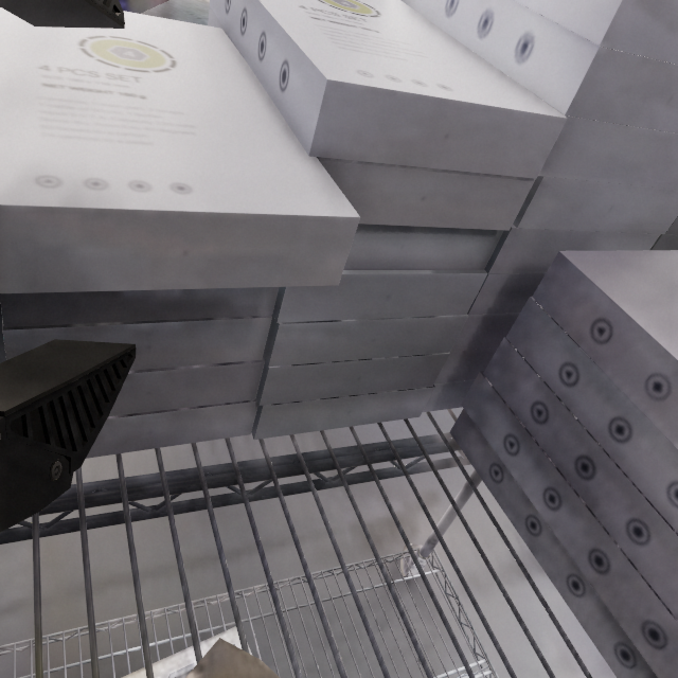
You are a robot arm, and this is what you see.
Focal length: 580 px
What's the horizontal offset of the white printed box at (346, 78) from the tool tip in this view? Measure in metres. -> 0.076 right
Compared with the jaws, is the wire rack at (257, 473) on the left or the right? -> right
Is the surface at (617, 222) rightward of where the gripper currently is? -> Yep
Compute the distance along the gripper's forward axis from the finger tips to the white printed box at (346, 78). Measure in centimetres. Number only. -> 2.7
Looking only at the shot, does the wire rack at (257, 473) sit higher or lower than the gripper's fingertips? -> Lower
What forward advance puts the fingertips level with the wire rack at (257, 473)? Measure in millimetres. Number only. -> 98
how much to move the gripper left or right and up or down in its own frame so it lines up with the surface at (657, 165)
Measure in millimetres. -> 228 right / 17 up
